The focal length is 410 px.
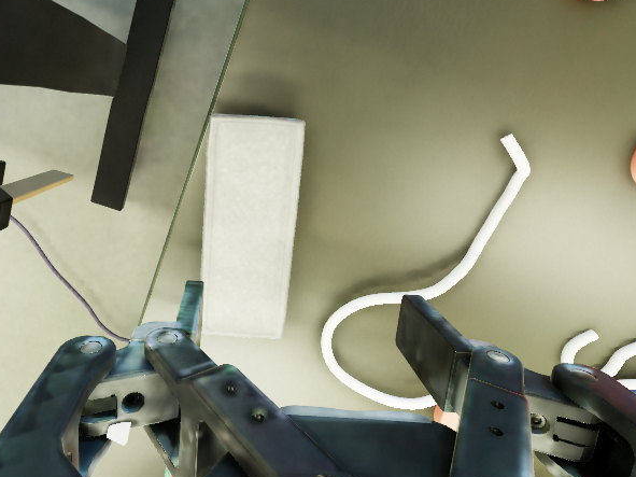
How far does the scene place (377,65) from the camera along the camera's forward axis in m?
0.237

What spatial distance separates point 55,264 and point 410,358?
103.7 cm

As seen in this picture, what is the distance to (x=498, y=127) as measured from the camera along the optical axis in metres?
0.264

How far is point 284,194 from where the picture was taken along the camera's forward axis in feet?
0.725

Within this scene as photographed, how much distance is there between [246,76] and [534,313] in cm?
23.8

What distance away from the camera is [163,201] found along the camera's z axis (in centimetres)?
94.0

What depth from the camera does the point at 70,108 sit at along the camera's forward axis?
0.827m

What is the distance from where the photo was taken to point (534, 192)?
0.281 metres

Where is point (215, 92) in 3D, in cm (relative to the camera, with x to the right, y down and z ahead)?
(-6.0, -8.6, 22.4)

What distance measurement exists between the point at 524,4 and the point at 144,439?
1.183ft

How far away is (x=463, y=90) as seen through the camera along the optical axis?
0.828ft

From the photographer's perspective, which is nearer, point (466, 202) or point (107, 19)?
point (466, 202)

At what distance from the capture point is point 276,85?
229mm

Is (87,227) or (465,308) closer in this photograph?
(465,308)

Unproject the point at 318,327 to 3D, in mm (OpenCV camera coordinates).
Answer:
(-4, 56, 284)

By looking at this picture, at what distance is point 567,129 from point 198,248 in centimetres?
23.0

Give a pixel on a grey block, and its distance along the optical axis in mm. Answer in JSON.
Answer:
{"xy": [242, 181], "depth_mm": 214}
